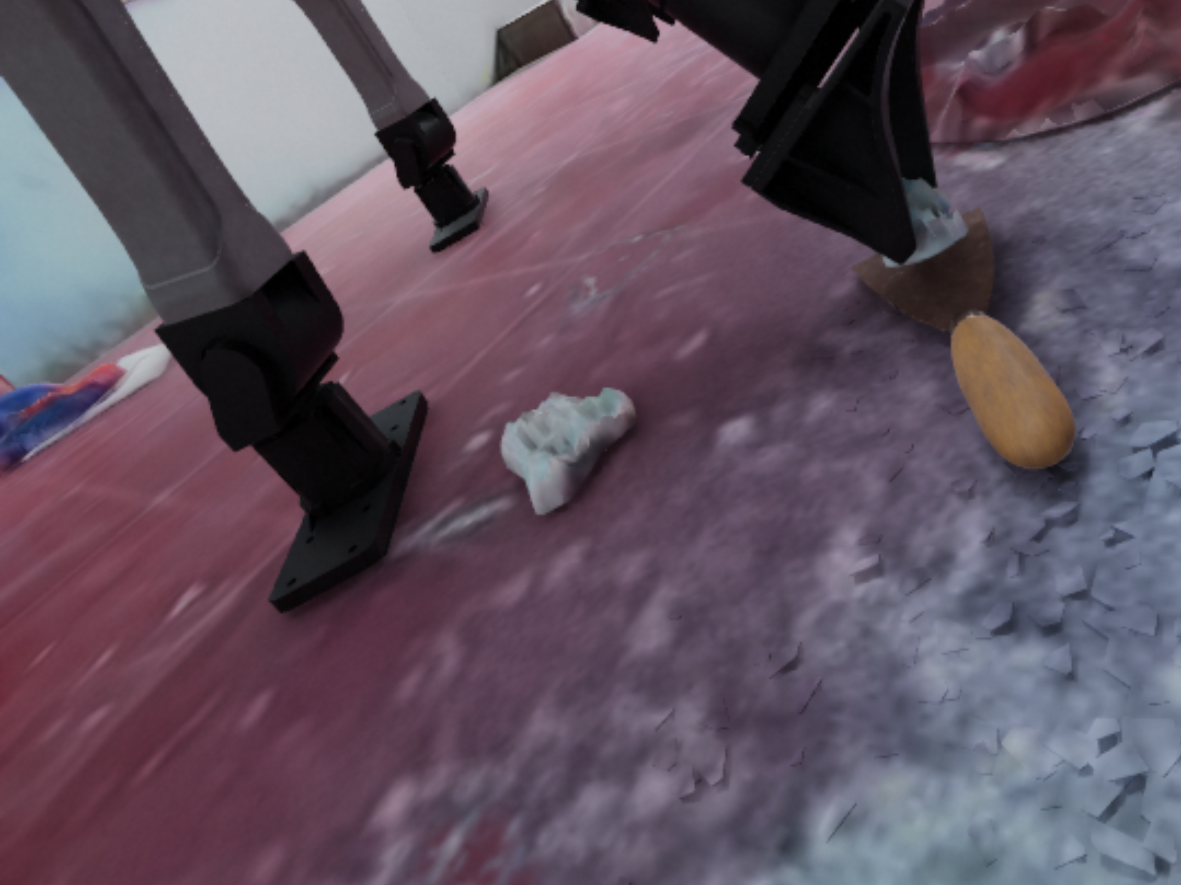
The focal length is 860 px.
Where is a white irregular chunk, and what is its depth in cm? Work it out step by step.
Position in the image: (583, 430)
Opposite edges: (518, 475), (629, 398)
Span in pixels = sqrt((629 - 518)^2 + (475 - 398)^2) = 135 px
Physical span ≈ 7.2 cm
Distance = focal length * physical span / span in pixels = 860 * 7.2 / 135 = 45.9 cm
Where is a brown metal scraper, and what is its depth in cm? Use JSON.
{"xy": [943, 285], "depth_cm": 40.3}
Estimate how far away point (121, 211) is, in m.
0.436
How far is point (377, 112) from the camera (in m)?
1.055
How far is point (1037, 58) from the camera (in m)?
0.552
